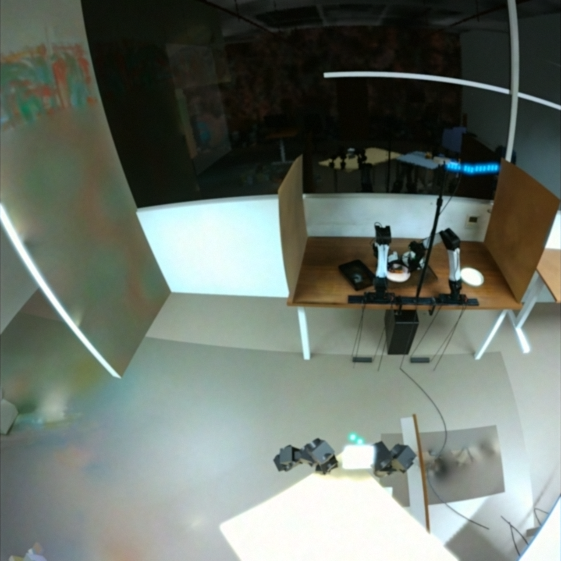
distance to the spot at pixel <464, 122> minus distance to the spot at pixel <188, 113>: -0.38 m
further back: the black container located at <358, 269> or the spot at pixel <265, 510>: The black container located at <358, 269>
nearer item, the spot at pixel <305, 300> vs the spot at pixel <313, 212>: The spot at pixel <305, 300>
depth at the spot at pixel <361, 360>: 2.17 m
